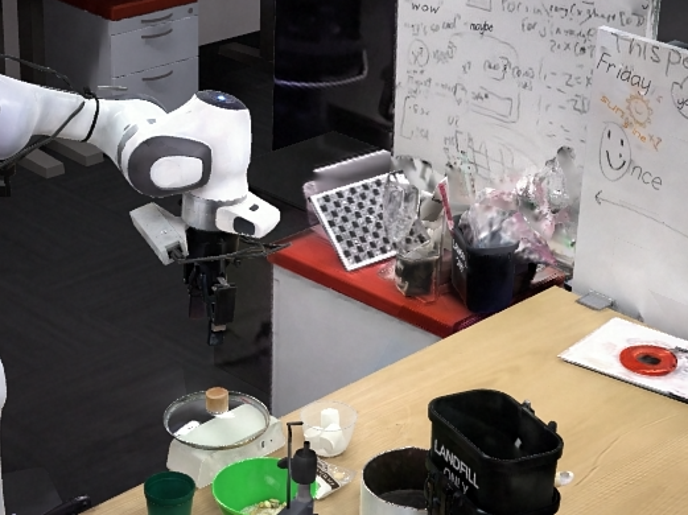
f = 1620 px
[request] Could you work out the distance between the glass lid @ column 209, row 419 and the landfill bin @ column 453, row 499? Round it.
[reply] ~2ft
